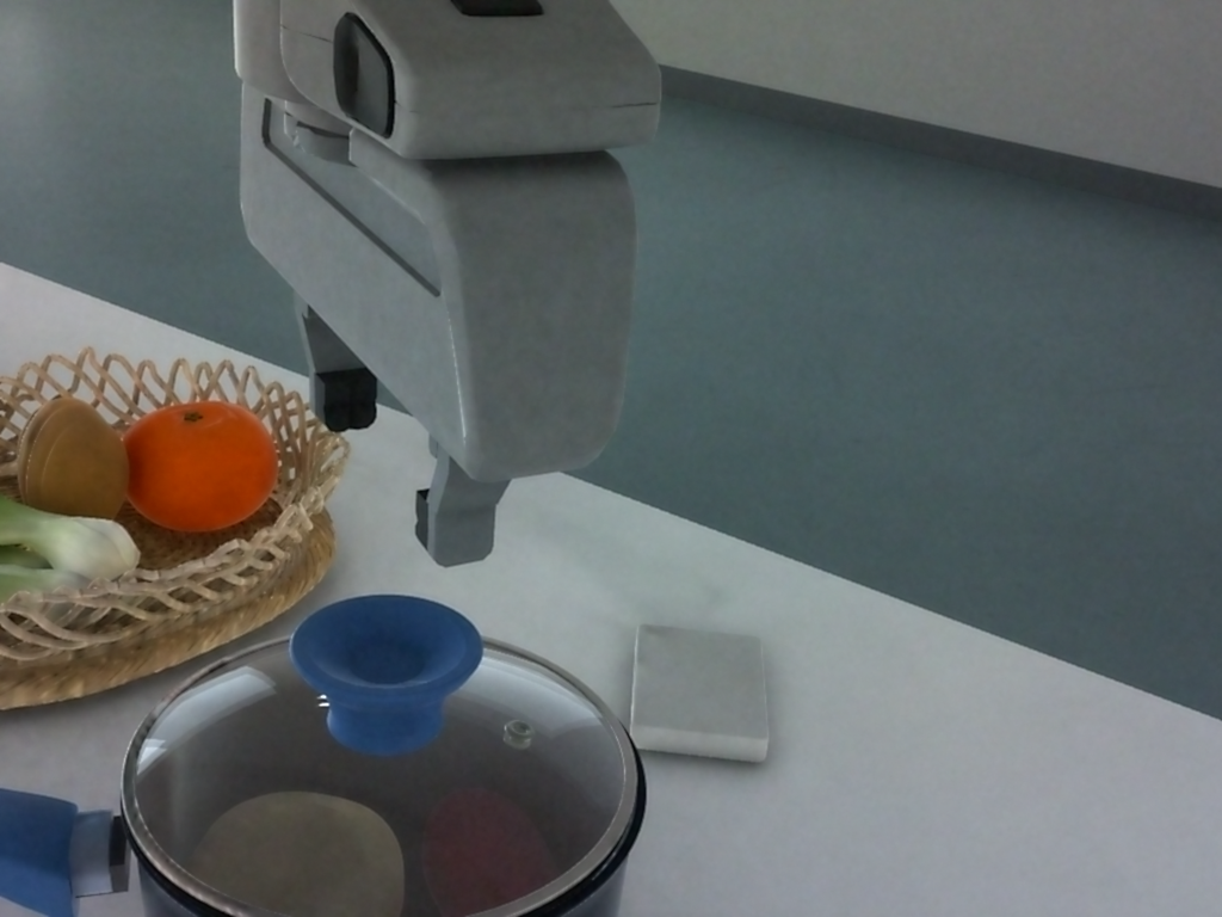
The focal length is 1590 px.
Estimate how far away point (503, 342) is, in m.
0.360
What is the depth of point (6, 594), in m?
0.714
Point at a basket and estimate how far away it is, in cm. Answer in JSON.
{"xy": [269, 568], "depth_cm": 74.9}
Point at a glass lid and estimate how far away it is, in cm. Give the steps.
Position in the image: (473, 798)
Endpoints: (125, 755), (633, 755)
Size in pixels = 633 - 125 = 508 px
True size ≈ 16.6 cm
Depth = focal length * true size / size in pixels = 1590 * 16.6 / 508 = 52.0 cm
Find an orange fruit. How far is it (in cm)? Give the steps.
Position in the image: (197, 491)
Endpoints: (196, 402), (205, 531)
Size in pixels = sqrt((205 - 196)^2 + (531 - 402)^2) = 129 px
True size ≈ 6.7 cm
Depth = focal length * true size / size in pixels = 1590 * 6.7 / 129 = 82.6 cm
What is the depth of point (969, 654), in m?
0.790
